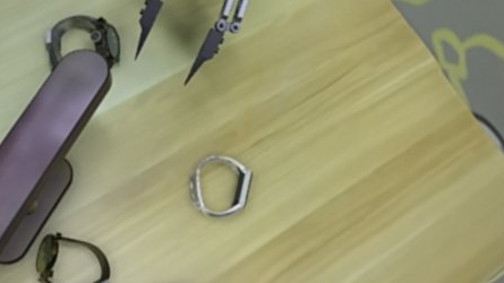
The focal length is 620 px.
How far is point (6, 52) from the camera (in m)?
0.676
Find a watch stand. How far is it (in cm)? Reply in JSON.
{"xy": [5, 239], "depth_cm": 48.5}
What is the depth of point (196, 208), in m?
0.679
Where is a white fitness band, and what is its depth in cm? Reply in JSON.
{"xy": [240, 194], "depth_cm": 67.6}
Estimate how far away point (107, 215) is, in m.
0.656
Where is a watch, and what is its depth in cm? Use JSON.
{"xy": [104, 42], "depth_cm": 66.1}
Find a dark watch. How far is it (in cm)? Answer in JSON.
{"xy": [50, 245], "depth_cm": 60.3}
